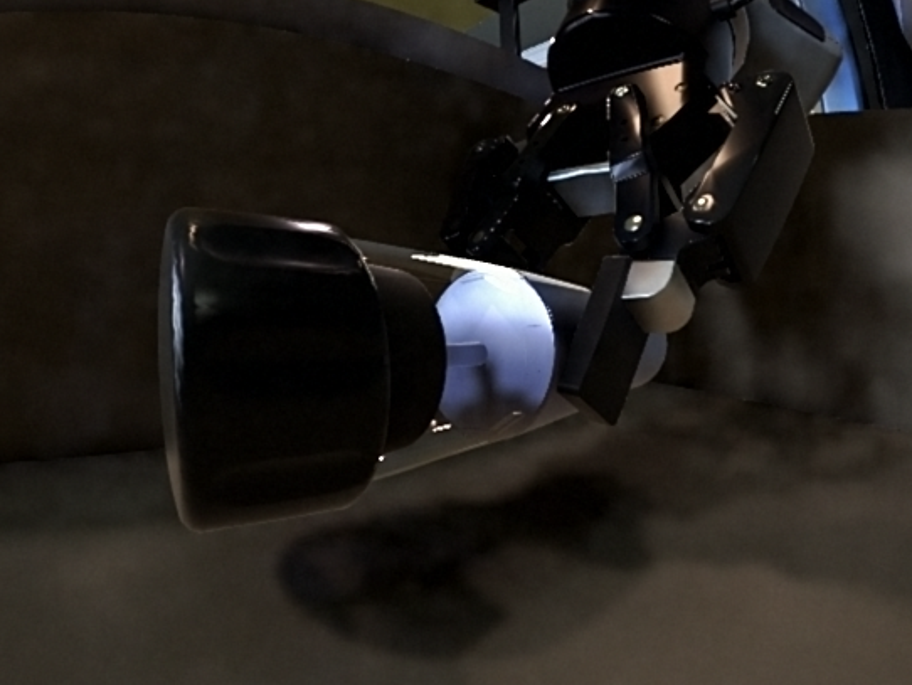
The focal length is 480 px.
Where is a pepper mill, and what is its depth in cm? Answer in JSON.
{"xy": [423, 362], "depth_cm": 7.8}
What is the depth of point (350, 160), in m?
0.194
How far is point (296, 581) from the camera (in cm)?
9.2
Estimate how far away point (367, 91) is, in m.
0.193
